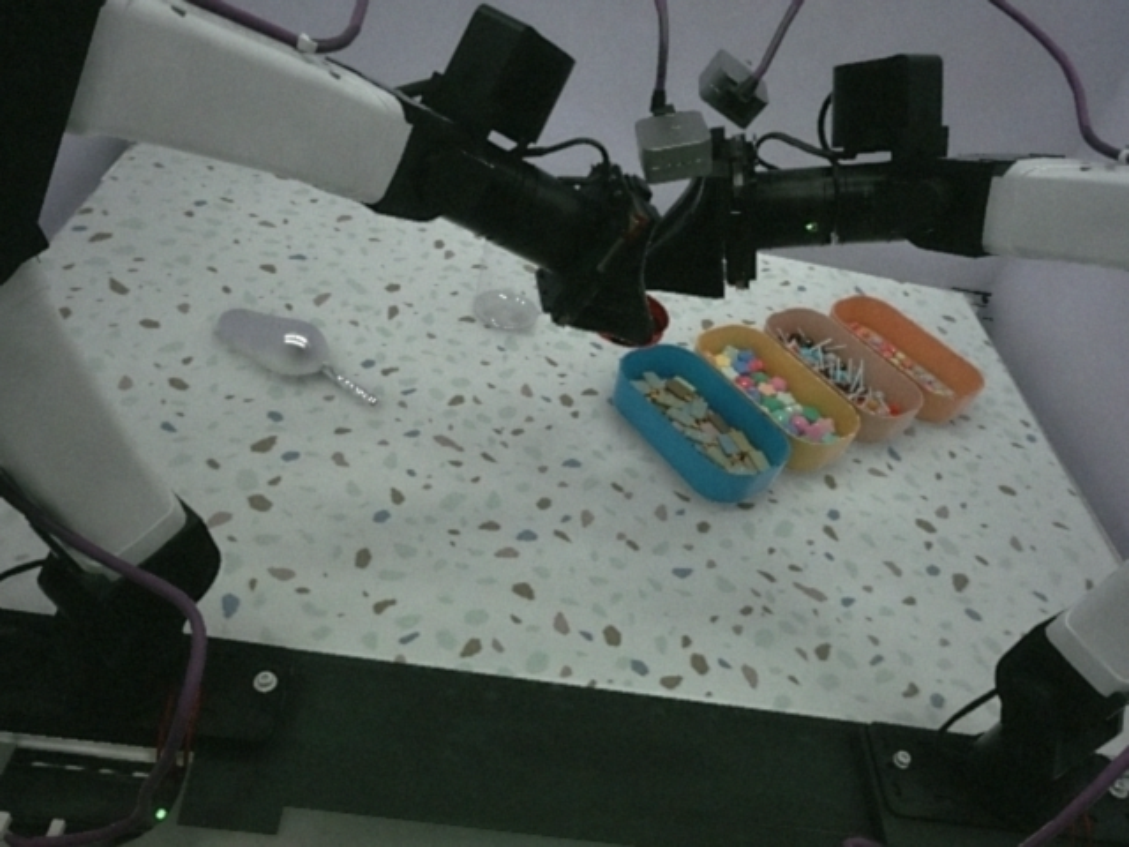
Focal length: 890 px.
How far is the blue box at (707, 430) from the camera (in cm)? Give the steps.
Physical span ≈ 19.7 cm
Edges: (628, 351), (765, 488)
Span in the image = √((765 − 628)² + (488 − 351)²) = 194 px
Distance from the camera = focal length × physical span / span in the image = 890 × 19.7 / 194 = 90.4 cm
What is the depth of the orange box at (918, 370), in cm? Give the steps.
Physical span ≈ 19.5 cm
Edges: (834, 303), (966, 409)
Span in the image = √((966 − 834)² + (409 − 303)²) = 169 px
Distance from the camera = focal length × physical span / span in the image = 890 × 19.5 / 169 = 102.7 cm
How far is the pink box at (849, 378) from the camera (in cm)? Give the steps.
Physical span ≈ 19.6 cm
Edges: (781, 310), (901, 430)
Span in the image = √((901 − 781)² + (430 − 310)²) = 170 px
Distance from the camera = focal length × physical span / span in the image = 890 × 19.6 / 170 = 102.6 cm
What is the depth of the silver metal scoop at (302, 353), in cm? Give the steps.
Physical span ≈ 5.0 cm
Edges: (295, 375), (312, 324)
Span in the image = √((312 − 295)² + (375 − 324)²) = 54 px
Distance from the camera = focal length × physical span / span in the image = 890 × 5.0 / 54 = 82.4 cm
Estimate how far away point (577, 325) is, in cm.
62.0
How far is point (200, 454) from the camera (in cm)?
73.7
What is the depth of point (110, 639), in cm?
49.6
